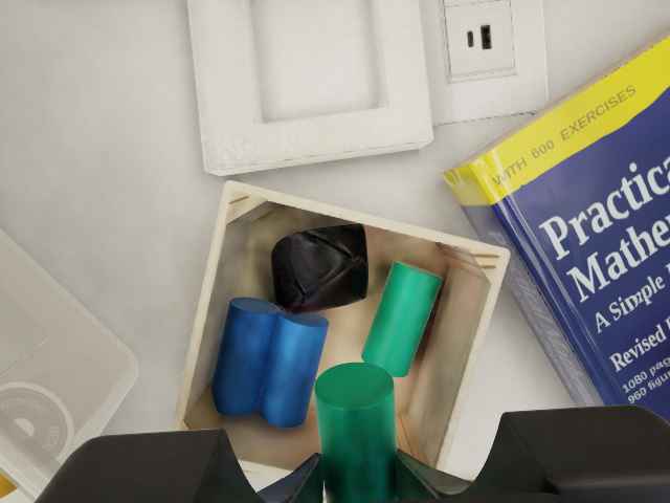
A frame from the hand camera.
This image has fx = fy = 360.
[request] Distance and direction, both horizontal and vertical, from the gripper's aim to the green block at 417,285? Report lengths in meters. Round it. Use a full sentence.
[reply] To point right at the green block at 417,285, I need to shift 0.04m to the right and 0.04m up.
[request] Operator check: the blue block at 236,381 left or right of TCP? Use a full sentence.
[reply] For alignment with the blue block at 236,381, the direction of travel is left.
[request] Looking at the gripper, is the blue cylinder at 276,403 off to its left or its right? Use a full sentence.
[reply] Measured against the claw, the blue cylinder at 276,403 lies left.
[request] the depth at the blue block at 236,381? Report lengths in meters. Round it. Use a full sentence.
[reply] The camera is separated from the blue block at 236,381 by 0.20m.
[request] Question for the scene: gripper goes 0.2m ahead in its facing direction — is the green block at 417,285 still beyond it? Return a boolean.
[reply] false
